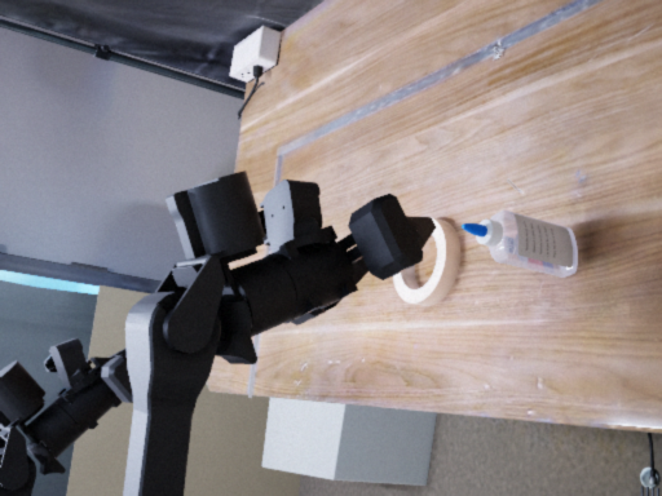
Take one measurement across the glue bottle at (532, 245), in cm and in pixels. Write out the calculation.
Actual size ≈ 5.5 cm
Opposite edges: (527, 268), (539, 219)
Apparent size = √((539 - 527)² + (268 - 219)²) = 50 px
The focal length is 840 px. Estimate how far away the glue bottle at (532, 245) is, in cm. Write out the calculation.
Distance = focal length · actual size / apparent size = 840 · 5.5 / 50 = 92.4 cm
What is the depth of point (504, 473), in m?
2.160
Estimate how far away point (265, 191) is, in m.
1.638
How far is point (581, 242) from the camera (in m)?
0.905
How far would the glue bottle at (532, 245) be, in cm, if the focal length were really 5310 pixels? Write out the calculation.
Distance = focal length · actual size / apparent size = 5310 · 5.5 / 50 = 584.1 cm
